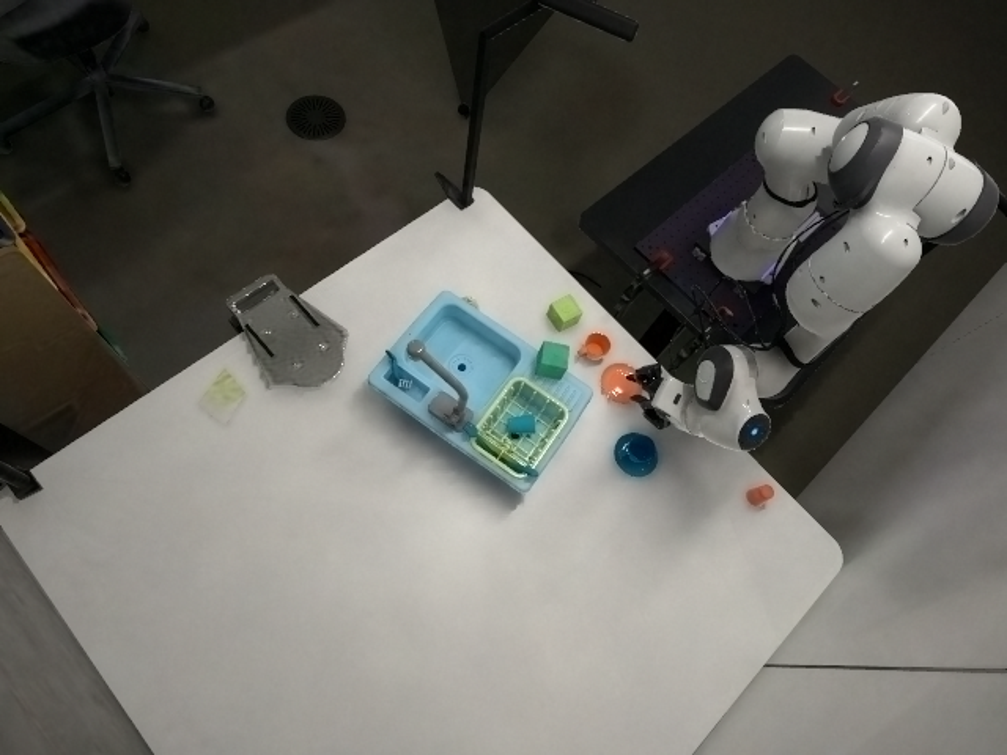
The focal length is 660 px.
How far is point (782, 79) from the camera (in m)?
1.788
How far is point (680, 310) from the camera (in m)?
1.453
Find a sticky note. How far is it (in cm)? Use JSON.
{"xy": [224, 387], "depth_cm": 135.1}
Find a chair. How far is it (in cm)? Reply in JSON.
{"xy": [49, 36], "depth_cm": 188.7}
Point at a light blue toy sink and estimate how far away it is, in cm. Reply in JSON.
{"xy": [457, 320], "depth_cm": 143.8}
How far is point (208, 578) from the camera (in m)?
1.216
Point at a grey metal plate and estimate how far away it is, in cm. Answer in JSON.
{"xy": [277, 340], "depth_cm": 138.7}
